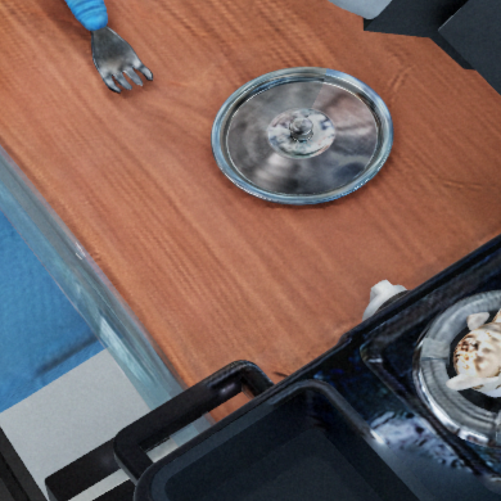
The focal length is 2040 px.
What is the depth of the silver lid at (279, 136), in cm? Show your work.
Actual size ≈ 9.9 cm
Edges: (210, 136), (392, 136)
Size in pixels = 392 − 210 = 182 px
Depth = focal length × actual size / size in pixels = 2040 × 9.9 / 182 = 111.0 cm
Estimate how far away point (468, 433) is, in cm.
94.6
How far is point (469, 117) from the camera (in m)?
1.110
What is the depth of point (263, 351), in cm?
104.3
